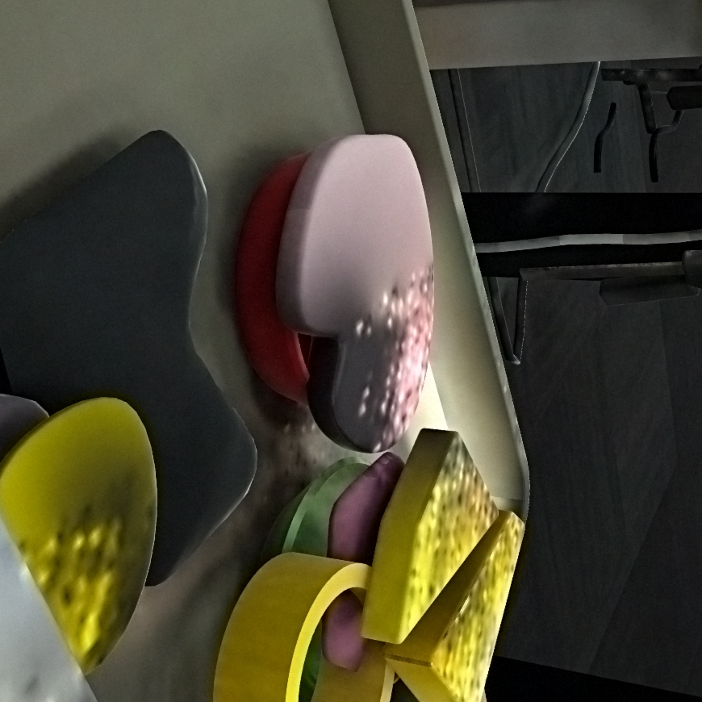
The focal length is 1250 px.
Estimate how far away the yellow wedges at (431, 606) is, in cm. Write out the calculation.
Actual size ≈ 7.7 cm
Edges: (410, 690), (470, 455)
Apparent size = sqrt((470 - 410)^2 + (690 - 455)^2) = 243 px
Depth = focal length * actual size / apparent size = 1250 * 7.7 / 243 = 39.6 cm
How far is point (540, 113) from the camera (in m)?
2.640
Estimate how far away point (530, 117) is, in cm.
259.1
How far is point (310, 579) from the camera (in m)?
0.368
